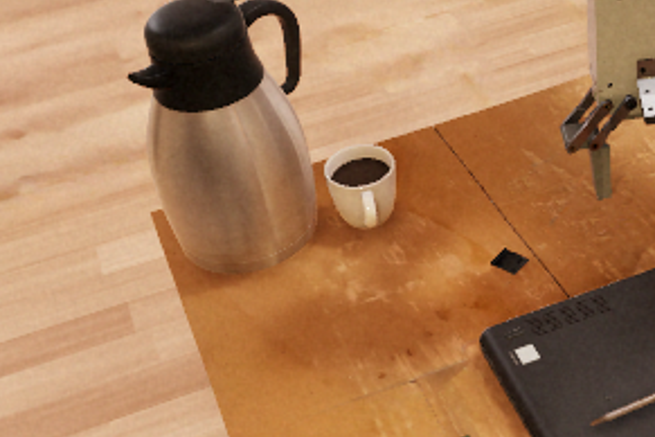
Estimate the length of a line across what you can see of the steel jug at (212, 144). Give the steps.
Actual size ~ 13.5 cm
Endpoints: (148, 161), (299, 123)
Size in pixels = sqrt((299 - 148)**2 + (161 - 123)**2) = 156 px
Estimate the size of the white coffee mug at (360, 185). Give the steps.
Actual size ~ 8.0 cm
Endpoints: (360, 144), (360, 226)
Size in pixels = 226 - 144 = 82 px
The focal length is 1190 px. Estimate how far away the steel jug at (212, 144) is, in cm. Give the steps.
Distance from the camera = focal length * actual size / size in pixels = 1190 * 13.5 / 156 = 103.0 cm
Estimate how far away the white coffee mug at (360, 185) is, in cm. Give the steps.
Distance from the camera = focal length * actual size / size in pixels = 1190 * 8.0 / 82 = 116.1 cm
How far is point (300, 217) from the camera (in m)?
1.093
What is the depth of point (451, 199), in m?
1.157
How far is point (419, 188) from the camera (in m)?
1.175
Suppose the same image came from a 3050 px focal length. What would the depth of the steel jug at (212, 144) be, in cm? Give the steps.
Distance from the camera = focal length * actual size / size in pixels = 3050 * 13.5 / 156 = 263.9 cm
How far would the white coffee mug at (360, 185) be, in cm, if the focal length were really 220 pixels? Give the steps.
Distance from the camera = focal length * actual size / size in pixels = 220 * 8.0 / 82 = 21.5 cm
